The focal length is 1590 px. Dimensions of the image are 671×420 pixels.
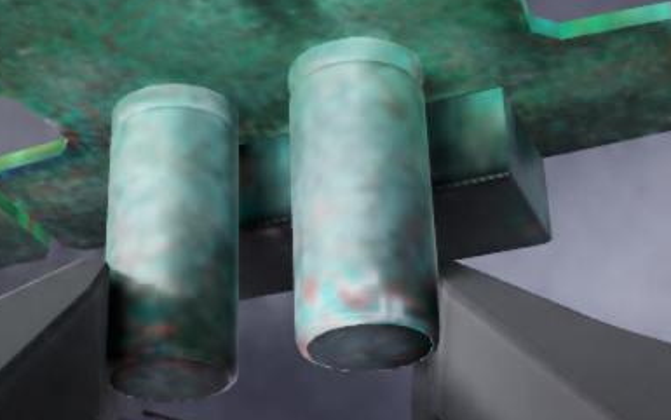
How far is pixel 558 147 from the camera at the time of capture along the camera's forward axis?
0.440 feet

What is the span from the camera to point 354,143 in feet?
0.37

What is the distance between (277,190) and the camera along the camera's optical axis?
0.420ft

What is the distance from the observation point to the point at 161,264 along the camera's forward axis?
0.378 feet

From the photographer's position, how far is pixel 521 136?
5.06 inches

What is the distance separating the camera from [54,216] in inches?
5.61

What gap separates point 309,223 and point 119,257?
15mm

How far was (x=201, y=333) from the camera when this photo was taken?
4.46 inches

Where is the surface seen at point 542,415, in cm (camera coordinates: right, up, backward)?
(1.0, -1.0, -8.2)

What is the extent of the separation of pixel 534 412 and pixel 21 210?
0.07 meters

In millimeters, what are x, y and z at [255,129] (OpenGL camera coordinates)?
(-7, 7, -130)

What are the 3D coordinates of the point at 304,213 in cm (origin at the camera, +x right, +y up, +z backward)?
(-0.2, 0.0, -11.3)

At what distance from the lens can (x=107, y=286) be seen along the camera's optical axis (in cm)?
11.5

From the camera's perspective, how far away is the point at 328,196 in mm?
112
